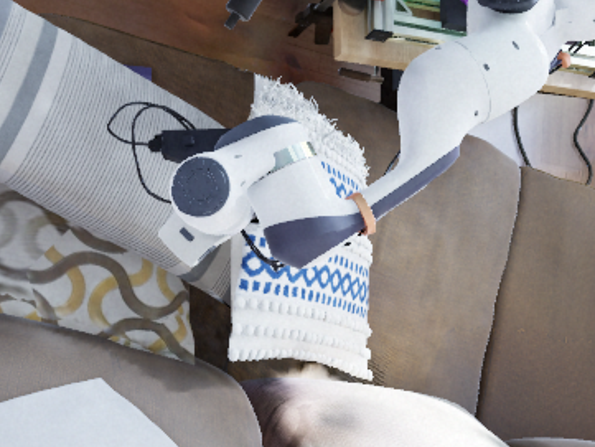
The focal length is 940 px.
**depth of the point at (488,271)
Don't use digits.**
One hundred ninety-seven centimetres

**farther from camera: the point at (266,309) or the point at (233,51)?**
The point at (233,51)

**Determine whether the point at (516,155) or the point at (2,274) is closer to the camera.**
The point at (2,274)

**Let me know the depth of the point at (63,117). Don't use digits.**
One hundred thirty-six centimetres

